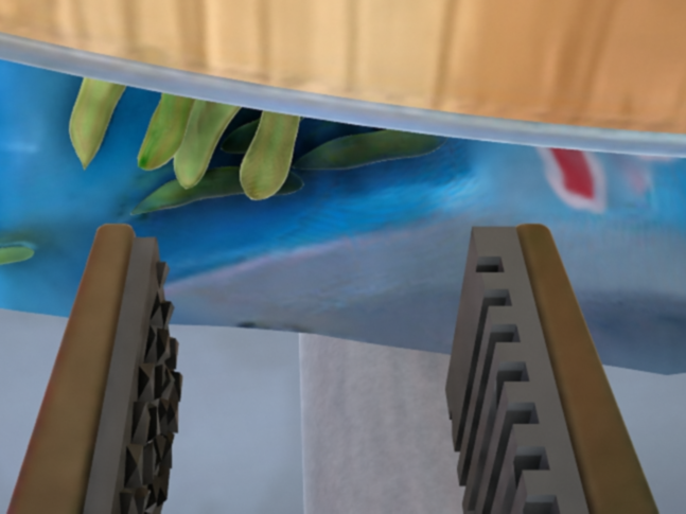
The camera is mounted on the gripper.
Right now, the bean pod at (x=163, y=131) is 6.5 inches from the gripper tips.
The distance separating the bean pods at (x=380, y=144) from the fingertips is 7.5 inches.
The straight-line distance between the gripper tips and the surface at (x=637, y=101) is 3.3 inches.
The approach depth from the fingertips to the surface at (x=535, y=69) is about 2.4 inches.
